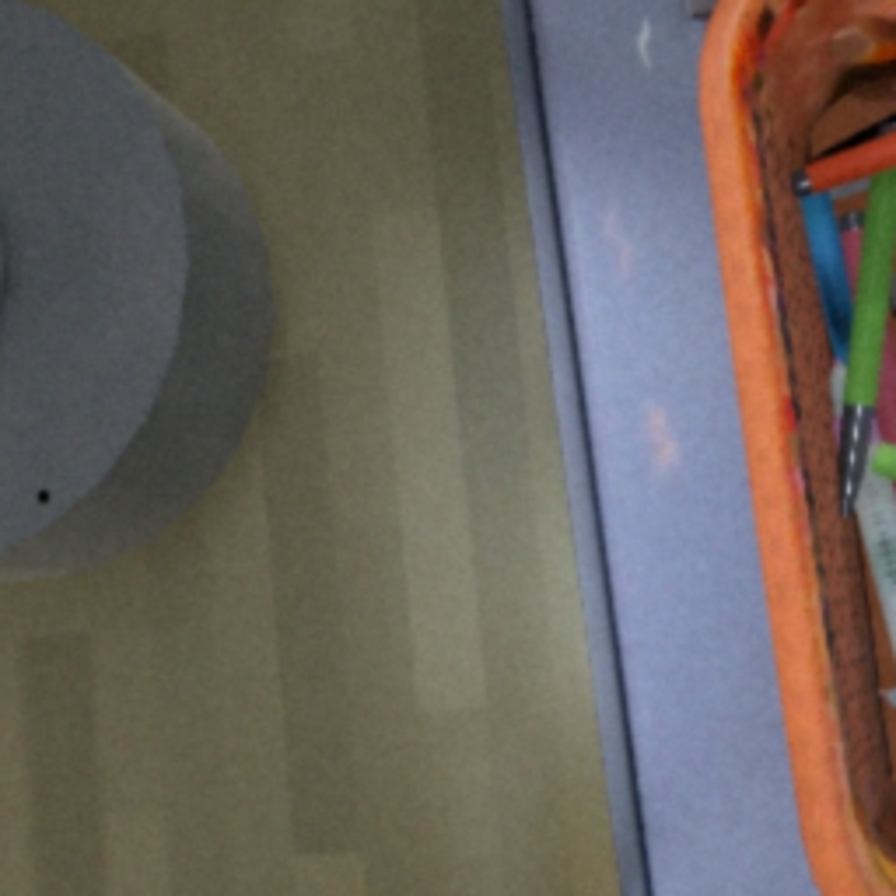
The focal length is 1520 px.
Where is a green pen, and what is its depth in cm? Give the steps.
Pixel: (873, 271)
Endpoints: (844, 517), (887, 171)
Apparent size = sqrt((887 - 844)^2 + (517 - 171)^2) = 349 px
True size: about 9.3 cm
Depth = focal length * true size / apparent size = 1520 * 9.3 / 349 = 40.5 cm
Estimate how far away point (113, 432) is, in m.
1.23
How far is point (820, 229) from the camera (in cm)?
41.6
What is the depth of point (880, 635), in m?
0.42
